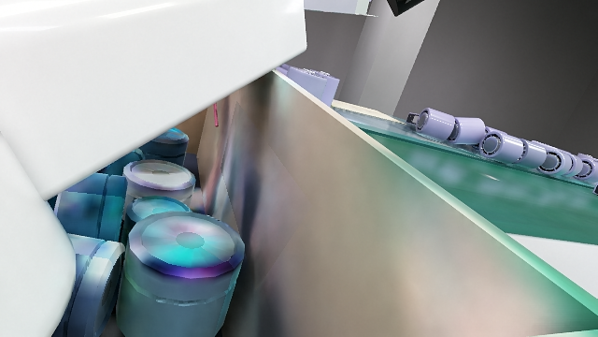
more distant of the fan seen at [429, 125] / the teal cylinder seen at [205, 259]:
The fan
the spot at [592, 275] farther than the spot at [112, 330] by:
16.2 cm
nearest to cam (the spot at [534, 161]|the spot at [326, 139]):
The spot at [326, 139]
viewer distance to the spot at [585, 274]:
24.4 cm
